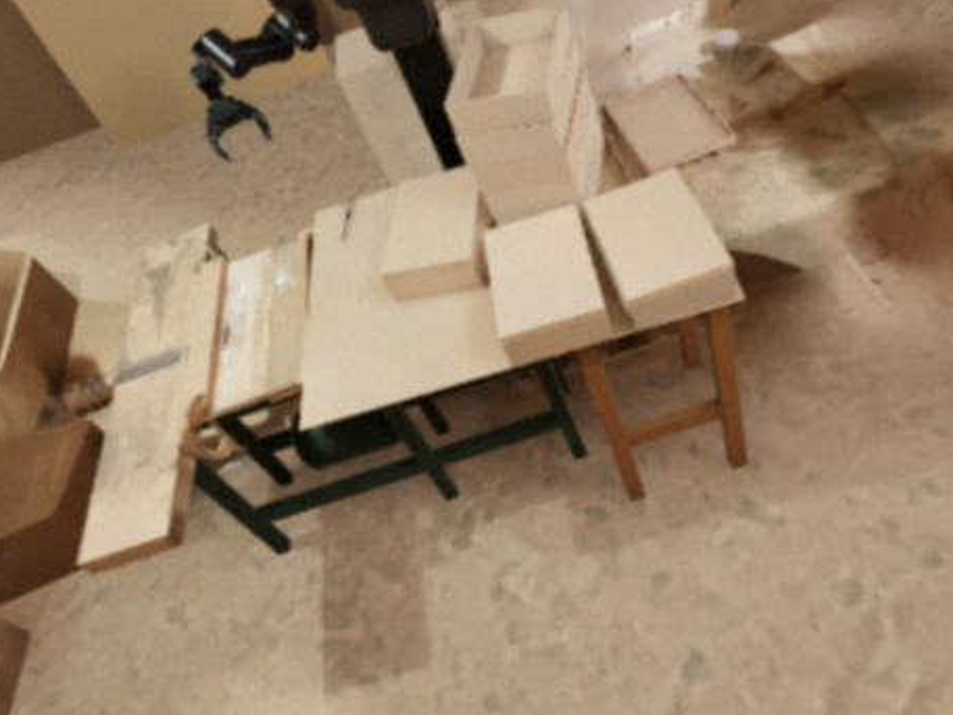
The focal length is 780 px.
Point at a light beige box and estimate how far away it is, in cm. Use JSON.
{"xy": [509, 78], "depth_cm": 186.7}
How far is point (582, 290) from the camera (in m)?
1.676
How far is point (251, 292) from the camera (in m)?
2.173
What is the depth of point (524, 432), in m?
2.356
